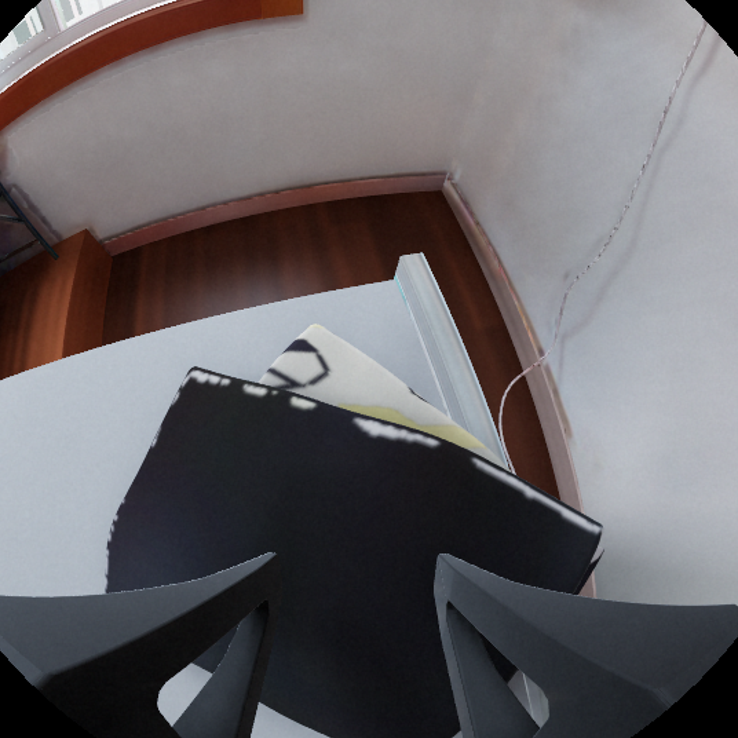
Q: Need depth of the point at <222, 233> from the camera. Use centimeters.
A: 104.8 centimeters
Q: Depth reading at the point at <232, 494> (centimeters)?
A: 11.0 centimeters
Q: Check: the point at <244, 251> nearer than 200 centimeters to camera? (Y/N)
A: Y
